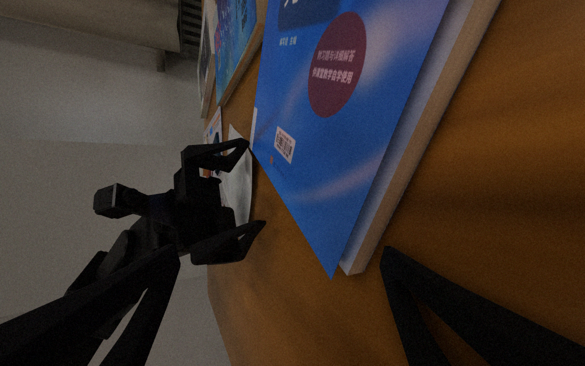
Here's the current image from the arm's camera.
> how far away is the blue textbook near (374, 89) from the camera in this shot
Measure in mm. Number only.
91
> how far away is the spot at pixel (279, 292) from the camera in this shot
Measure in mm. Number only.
237
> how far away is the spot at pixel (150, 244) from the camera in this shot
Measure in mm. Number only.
294
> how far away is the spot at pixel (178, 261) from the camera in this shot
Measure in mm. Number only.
106
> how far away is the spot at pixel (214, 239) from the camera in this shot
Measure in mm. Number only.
224
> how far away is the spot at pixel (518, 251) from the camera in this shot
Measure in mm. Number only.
72
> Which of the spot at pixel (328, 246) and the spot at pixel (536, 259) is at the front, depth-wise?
spot at pixel (536, 259)
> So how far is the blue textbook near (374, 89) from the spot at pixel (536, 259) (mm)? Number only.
78
